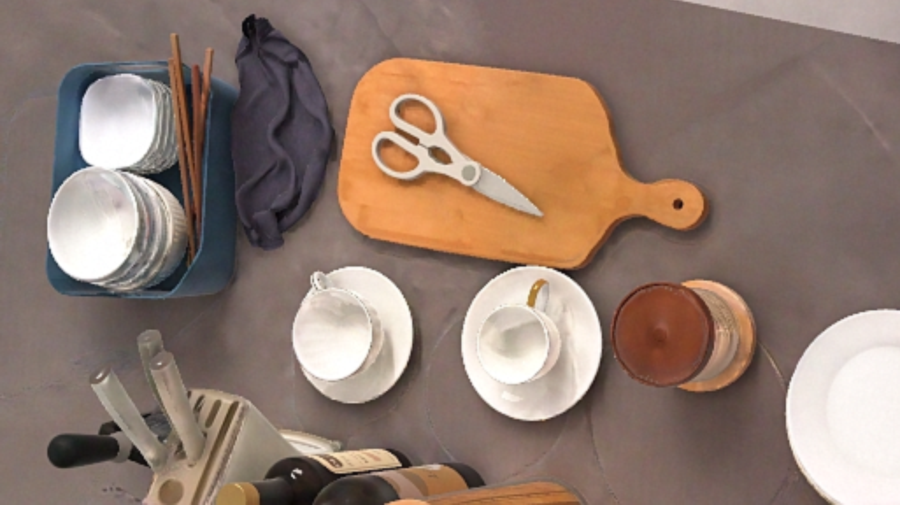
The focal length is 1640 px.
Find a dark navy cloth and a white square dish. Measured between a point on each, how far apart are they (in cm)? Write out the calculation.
Dark navy cloth: at (288, 100), depth ≈ 170.2 cm
White square dish: at (121, 125), depth ≈ 173.6 cm
Gap in the image plane ≈ 18.4 cm
Depth gap = 173.6 - 170.2 = 3.4 cm
Straight-line distance = sqrt(gap in the image plane^2 + depth gap^2) = sqrt(18.4^2 + 3.4^2) = 18.7 cm
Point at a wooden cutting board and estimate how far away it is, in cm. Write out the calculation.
Location: (567, 134)
Edge pixels: (513, 262), (540, 73)
Size in the image = sqrt((540 - 513)^2 + (262 - 73)^2) = 191 px
Real size ≈ 18.4 cm
Distance from the camera = focal length * real size / size in the image = 1640 * 18.4 / 191 = 158.0 cm
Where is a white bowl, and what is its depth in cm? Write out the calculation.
Location: (85, 216)
Edge pixels: (97, 167), (97, 282)
Size in the image = 282 - 167 = 115 px
Real size ≈ 11.7 cm
Distance from the camera = focal length * real size / size in the image = 1640 * 11.7 / 115 = 166.9 cm
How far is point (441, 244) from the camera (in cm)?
161.1
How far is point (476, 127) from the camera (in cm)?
161.0
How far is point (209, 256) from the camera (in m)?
1.665
